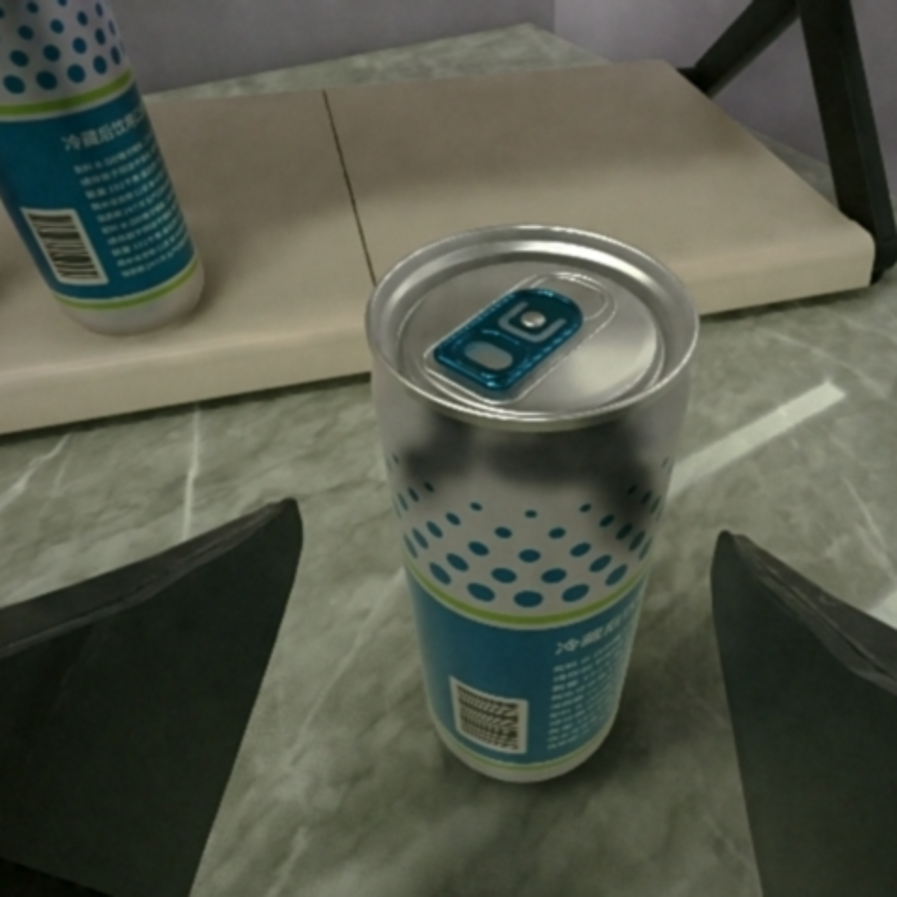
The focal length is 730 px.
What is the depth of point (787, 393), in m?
0.307
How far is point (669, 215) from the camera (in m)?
0.353
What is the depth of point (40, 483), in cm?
26.2
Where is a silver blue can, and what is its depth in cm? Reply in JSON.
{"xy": [499, 509], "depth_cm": 10.9}
